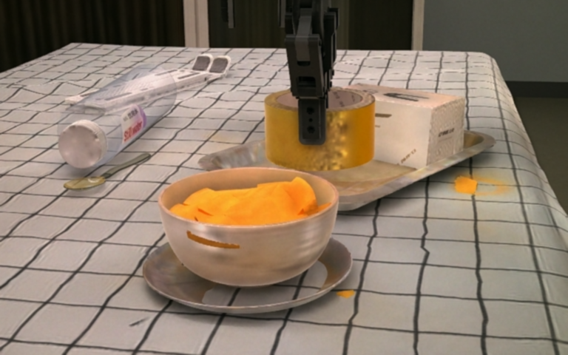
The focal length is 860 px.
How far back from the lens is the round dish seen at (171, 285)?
Roughly 565 millimetres from the viewpoint.
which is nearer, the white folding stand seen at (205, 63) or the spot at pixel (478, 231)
The spot at pixel (478, 231) is nearer the lens.
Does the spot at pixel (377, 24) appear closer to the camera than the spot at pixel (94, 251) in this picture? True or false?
false
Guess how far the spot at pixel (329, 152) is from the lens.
718 millimetres, roughly.
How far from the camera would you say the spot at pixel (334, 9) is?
The depth is 696 millimetres.
